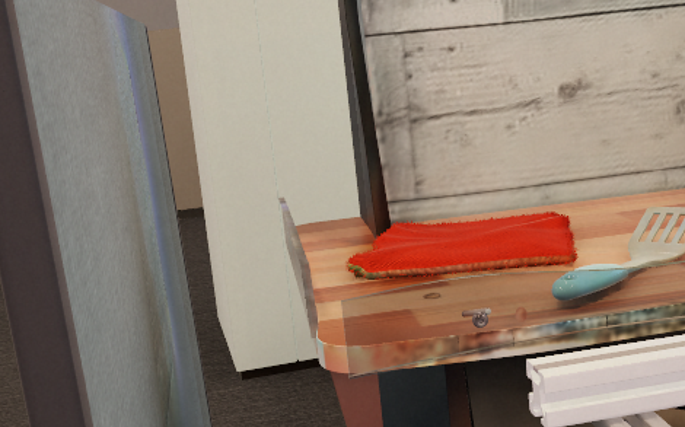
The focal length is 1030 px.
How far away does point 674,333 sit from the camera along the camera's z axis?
1.410 feet

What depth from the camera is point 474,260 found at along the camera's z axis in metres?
0.498

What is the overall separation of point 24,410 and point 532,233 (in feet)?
5.413

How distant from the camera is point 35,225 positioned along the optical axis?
0.260 meters

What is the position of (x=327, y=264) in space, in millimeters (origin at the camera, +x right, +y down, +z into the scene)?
(-8, 27, 550)

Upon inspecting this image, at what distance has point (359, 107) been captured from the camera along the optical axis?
58.7 cm

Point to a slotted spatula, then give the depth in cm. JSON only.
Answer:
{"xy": [660, 254], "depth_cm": 47.8}

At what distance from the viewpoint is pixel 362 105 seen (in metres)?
0.586

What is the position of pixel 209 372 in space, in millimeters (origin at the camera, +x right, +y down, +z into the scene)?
(-266, 319, 2080)

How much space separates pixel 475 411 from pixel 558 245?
0.384ft

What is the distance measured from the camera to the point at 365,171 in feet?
2.006

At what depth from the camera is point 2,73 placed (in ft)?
0.829

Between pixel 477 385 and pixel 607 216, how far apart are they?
21.0cm

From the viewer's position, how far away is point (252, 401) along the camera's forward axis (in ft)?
6.173
